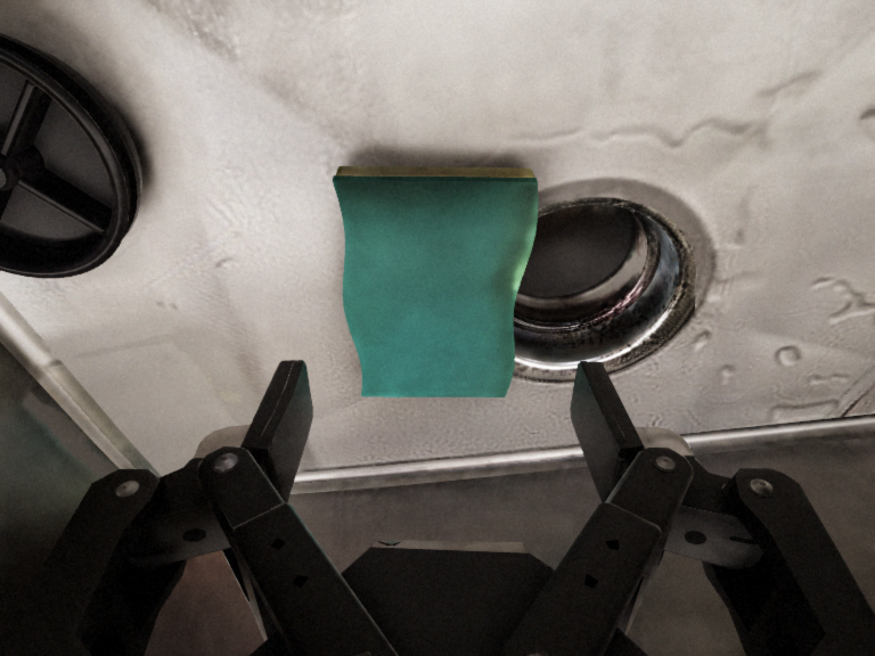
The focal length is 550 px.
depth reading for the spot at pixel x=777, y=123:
7.6in.
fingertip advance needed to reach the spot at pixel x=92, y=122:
1.2in.
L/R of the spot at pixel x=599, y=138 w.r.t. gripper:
Right.
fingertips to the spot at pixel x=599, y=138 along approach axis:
2.4in.
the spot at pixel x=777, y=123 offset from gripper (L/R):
4.7in to the right.
